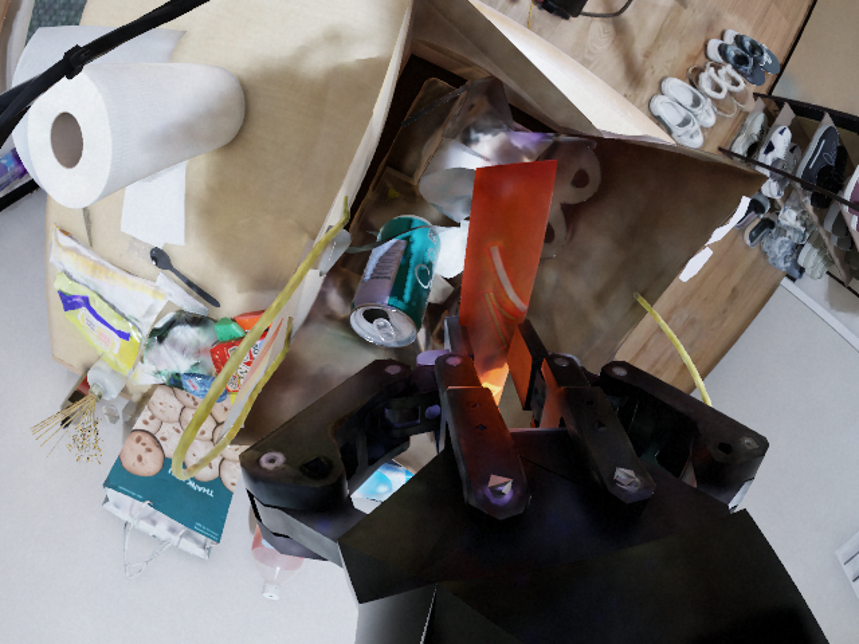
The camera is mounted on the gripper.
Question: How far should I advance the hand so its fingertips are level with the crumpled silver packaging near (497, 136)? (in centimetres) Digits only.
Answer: 25

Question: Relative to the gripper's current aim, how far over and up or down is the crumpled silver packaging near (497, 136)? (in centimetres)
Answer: 5 to the right, then 10 up

